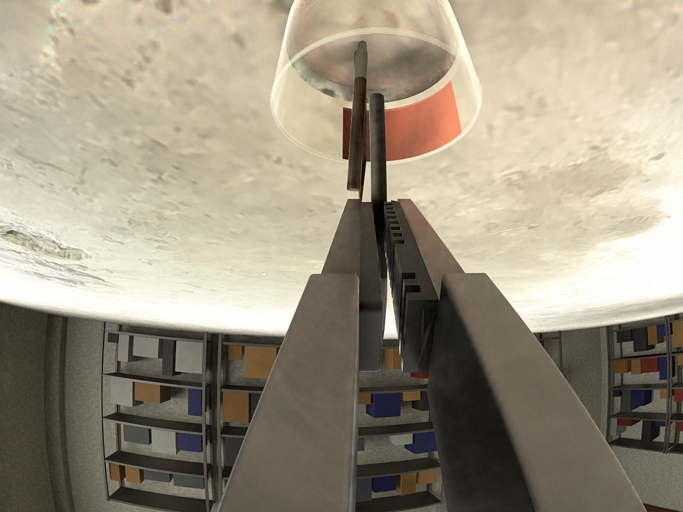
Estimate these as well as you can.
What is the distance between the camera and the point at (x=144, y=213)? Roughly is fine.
0.30 m

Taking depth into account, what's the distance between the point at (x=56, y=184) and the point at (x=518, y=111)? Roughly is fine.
0.35 m

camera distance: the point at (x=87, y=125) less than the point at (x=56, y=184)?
yes

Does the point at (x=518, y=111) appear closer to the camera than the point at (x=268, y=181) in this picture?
yes

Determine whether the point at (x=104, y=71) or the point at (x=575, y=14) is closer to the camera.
the point at (x=575, y=14)

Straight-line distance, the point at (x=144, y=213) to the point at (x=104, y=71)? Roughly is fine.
0.20 m

